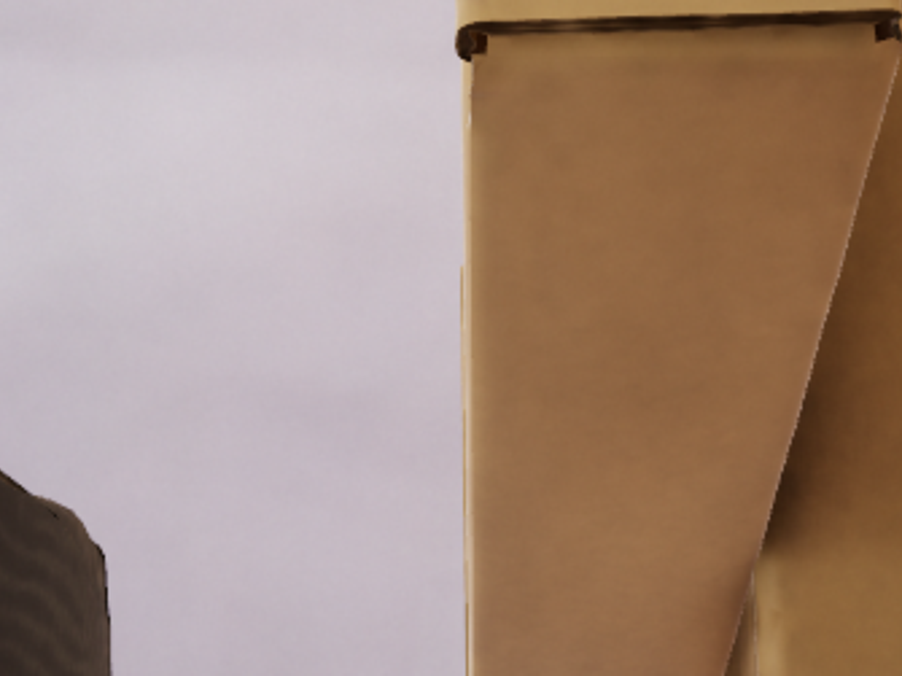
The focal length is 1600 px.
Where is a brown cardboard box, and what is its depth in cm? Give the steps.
Pixel: (607, 82)
Edges: (460, 139), (877, 132)
Size in pixels = √((877 - 460)² + (139 - 132)²) = 417 px
Physical size ≈ 3.0 cm
Depth = focal length · physical size / size in pixels = 1600 · 3.0 / 417 = 11.5 cm
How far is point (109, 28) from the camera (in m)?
0.595
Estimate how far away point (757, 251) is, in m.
0.126
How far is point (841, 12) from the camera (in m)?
0.109
